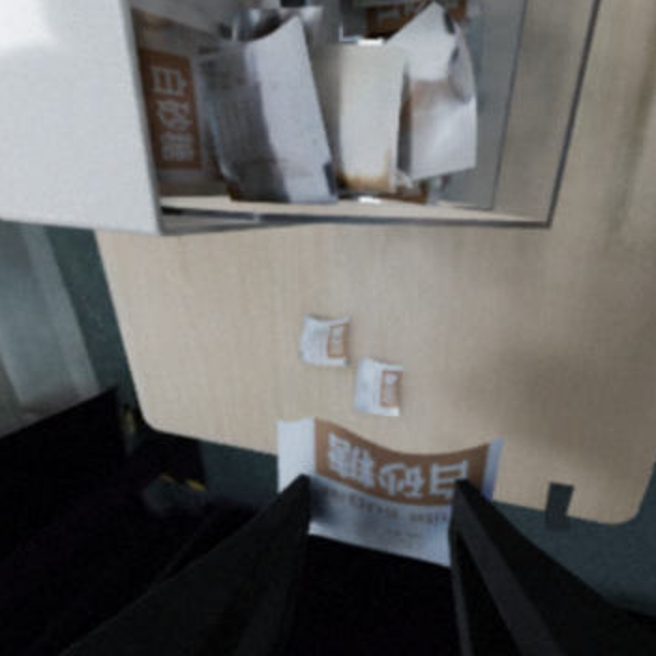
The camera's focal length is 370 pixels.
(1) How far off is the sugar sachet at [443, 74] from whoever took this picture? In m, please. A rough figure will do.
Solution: 0.12 m.
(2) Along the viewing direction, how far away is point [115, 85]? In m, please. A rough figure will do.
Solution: 0.10 m.
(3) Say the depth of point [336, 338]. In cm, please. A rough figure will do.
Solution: 38 cm.
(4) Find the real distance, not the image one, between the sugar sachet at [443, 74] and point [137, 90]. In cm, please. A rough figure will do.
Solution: 9 cm.
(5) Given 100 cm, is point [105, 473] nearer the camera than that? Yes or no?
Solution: No.
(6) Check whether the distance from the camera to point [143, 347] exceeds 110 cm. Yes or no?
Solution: No.
